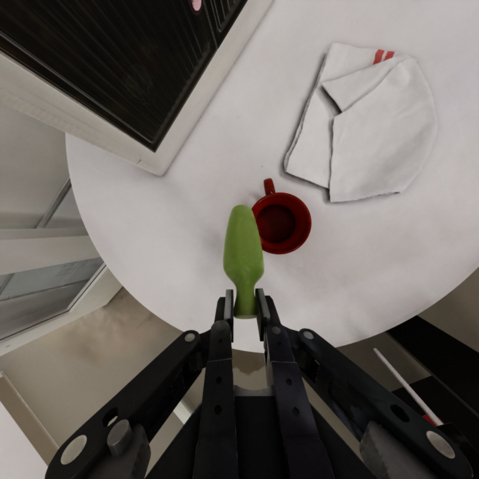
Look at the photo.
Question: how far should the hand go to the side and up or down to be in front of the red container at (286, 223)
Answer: right by 0.087 meters and up by 0.036 meters

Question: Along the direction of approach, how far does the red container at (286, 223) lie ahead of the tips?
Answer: 0.176 meters

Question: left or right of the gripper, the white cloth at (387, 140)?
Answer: right

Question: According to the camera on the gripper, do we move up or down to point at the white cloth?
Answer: up

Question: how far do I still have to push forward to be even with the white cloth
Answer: 0.153 meters

